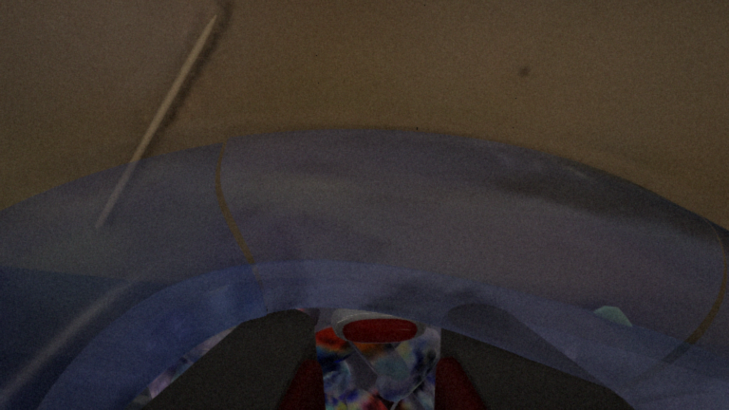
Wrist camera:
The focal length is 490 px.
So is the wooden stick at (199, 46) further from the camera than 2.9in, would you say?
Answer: Yes
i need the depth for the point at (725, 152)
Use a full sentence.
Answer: Looking through the camera, the point at (725, 152) is about 5.0in away.
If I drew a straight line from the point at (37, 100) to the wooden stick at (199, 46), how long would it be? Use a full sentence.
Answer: The 3D distance between the point at (37, 100) and the wooden stick at (199, 46) comes to 1.8in.
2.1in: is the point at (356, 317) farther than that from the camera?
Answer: Yes
